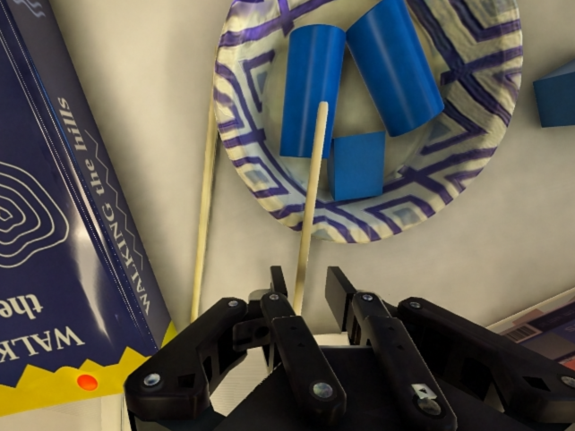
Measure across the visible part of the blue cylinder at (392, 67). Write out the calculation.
Physical size ~ 6.1 cm
Edge pixels: (370, 8), (416, 128)
Size in the image = sqrt((416 - 370)**2 + (128 - 8)**2) = 129 px
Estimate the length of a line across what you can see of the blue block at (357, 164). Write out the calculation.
Physical size ~ 3.7 cm
Edge pixels: (354, 135), (362, 197)
Size in the image = sqrt((362 - 354)**2 + (197 - 135)**2) = 63 px
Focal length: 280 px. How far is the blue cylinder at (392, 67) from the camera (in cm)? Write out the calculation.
Distance from the camera = focal length * physical size / size in the image = 280 * 6.1 / 129 = 13.2 cm
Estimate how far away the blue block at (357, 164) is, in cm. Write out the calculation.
Distance from the camera = focal length * physical size / size in the image = 280 * 3.7 / 63 = 16.4 cm
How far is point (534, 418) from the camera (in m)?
0.08
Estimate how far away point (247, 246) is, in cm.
20.2
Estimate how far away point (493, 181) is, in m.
0.19
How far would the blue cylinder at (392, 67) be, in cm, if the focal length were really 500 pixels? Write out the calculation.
Distance from the camera = focal length * physical size / size in the image = 500 * 6.1 / 129 = 23.6 cm
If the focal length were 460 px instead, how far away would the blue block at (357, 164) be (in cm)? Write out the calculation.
Distance from the camera = focal length * physical size / size in the image = 460 * 3.7 / 63 = 27.0 cm
